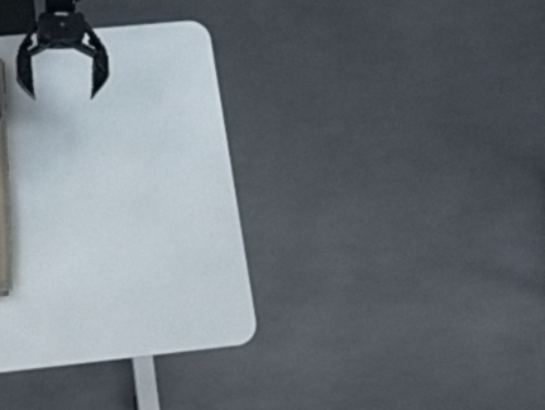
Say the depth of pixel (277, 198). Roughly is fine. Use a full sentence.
The camera sees pixel (277, 198) at a depth of 4.0 meters.
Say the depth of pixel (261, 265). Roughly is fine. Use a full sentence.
The camera sees pixel (261, 265) at a depth of 4.0 meters.
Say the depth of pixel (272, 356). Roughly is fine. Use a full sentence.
The camera sees pixel (272, 356) at a depth of 3.9 meters.
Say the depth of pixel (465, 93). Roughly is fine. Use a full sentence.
The camera sees pixel (465, 93) at a depth of 4.2 meters.
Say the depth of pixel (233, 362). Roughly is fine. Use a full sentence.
The camera sees pixel (233, 362) at a depth of 3.9 meters.
